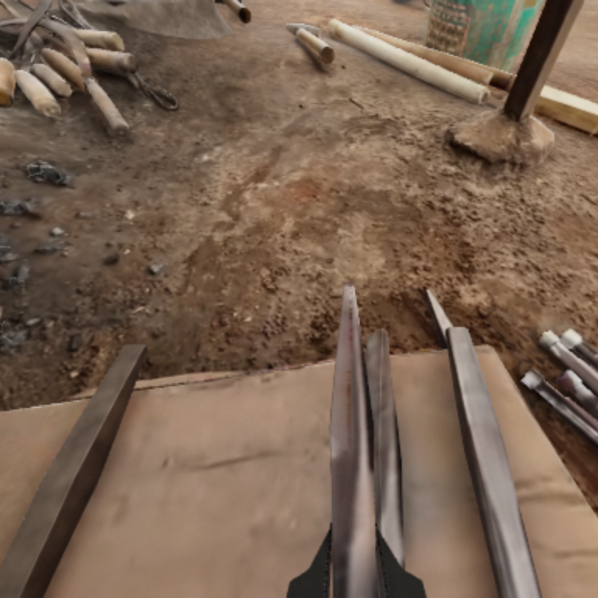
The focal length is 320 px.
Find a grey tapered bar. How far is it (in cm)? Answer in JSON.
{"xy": [348, 566], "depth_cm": 11.3}
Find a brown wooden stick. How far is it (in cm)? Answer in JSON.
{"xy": [439, 59], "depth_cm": 85.8}
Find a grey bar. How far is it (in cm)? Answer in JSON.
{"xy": [91, 457], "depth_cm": 17.5}
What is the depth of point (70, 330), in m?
0.397
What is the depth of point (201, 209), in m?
0.546
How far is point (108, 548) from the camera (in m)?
0.161
